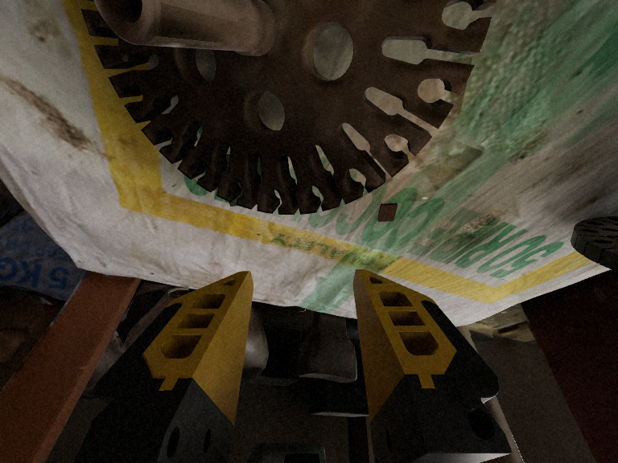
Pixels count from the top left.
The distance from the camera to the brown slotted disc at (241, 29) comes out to 80 mm.
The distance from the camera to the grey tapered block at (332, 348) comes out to 455 mm.
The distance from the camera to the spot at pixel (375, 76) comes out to 102 mm.
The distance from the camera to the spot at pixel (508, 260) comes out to 310 mm.
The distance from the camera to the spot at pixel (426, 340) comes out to 87 mm.
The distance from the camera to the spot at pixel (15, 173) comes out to 226 mm.
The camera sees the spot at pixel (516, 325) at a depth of 1250 mm.
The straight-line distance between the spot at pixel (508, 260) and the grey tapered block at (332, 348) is 304 mm.
